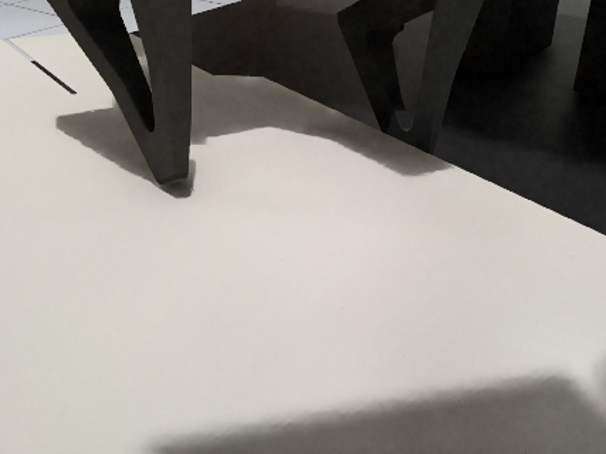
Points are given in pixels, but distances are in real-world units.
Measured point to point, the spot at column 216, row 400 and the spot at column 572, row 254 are 10 cm apart.
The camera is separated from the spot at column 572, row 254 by 17 cm.
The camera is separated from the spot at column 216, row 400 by 12 cm.
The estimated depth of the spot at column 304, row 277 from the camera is 16 cm.
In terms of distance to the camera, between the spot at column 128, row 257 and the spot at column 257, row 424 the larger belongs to the spot at column 128, row 257.
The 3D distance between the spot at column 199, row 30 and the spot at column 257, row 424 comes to 45 cm.
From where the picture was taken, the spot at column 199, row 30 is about 52 cm away.
